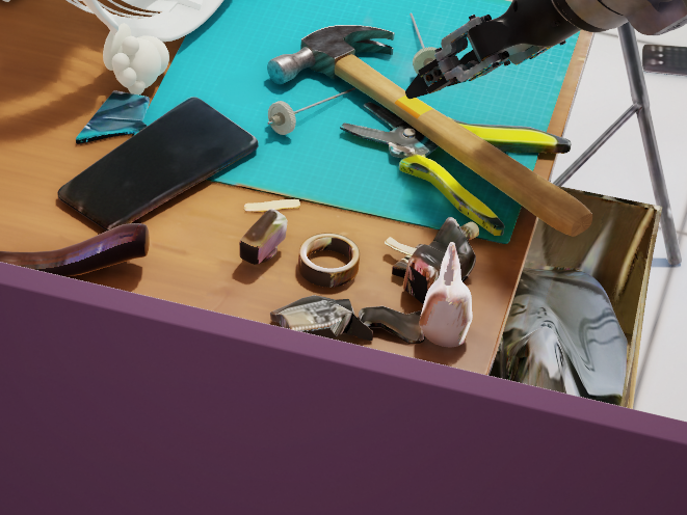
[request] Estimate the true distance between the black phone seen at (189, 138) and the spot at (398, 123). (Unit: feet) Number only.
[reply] 0.6
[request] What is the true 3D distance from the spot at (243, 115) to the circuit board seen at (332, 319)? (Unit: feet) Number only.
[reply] 0.9
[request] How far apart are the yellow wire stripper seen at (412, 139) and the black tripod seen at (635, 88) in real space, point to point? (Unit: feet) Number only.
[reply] 1.7
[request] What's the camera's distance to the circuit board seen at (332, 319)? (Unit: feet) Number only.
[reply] 6.2
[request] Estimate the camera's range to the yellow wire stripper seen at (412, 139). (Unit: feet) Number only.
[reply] 6.8
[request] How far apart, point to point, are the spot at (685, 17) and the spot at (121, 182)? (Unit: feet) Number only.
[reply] 1.5
